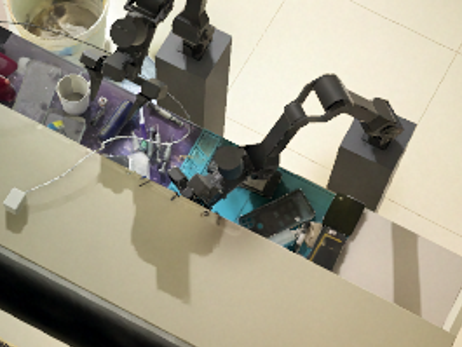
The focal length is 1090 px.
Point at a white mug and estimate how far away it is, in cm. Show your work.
Position in the image: (67, 89)
Edges: (74, 75), (74, 114)
Size in pixels = 114 − 75 = 39 px
Actual size ≈ 9.1 cm
Distance = focal length × actual size / size in pixels = 1090 × 9.1 / 39 = 254.3 cm
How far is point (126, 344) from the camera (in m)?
2.443
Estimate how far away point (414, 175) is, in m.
3.392
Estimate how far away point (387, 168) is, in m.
2.581
